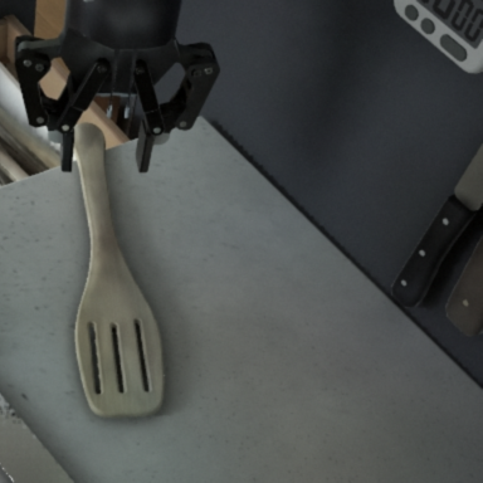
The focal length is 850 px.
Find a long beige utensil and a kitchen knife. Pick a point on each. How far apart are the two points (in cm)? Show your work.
Long beige utensil: pixel (98, 307), depth ≈ 62.1 cm
Kitchen knife: pixel (424, 257), depth ≈ 62.3 cm
Offset across the image ≈ 24.1 cm
Depth offset = 62.3 - 62.1 = 0.2 cm
Straight-line distance = √(offset across the image² + depth offset²) = √(24.1² + 0.2²) = 24.1 cm
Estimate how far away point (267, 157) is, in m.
0.769
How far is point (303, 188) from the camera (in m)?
0.742
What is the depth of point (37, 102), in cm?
58.2
